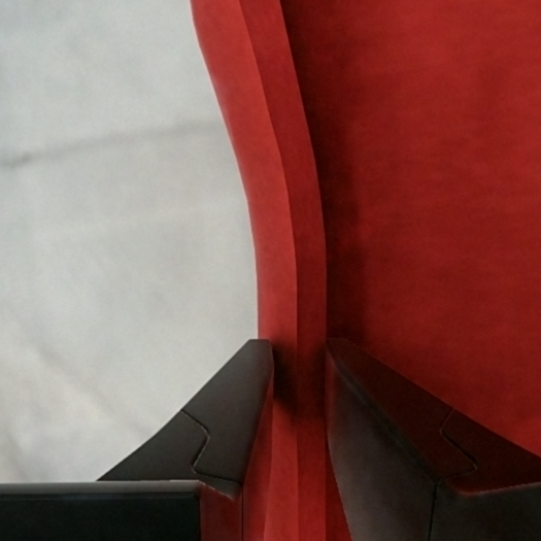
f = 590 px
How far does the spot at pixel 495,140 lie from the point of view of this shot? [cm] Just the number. 10.4
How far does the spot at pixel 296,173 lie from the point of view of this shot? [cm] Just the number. 9.9
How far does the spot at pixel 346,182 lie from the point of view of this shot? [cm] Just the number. 11.9
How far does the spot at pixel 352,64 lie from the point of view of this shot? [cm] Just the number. 11.2
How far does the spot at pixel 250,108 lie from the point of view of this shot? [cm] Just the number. 9.6
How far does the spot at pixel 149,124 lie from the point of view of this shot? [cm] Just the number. 23.8
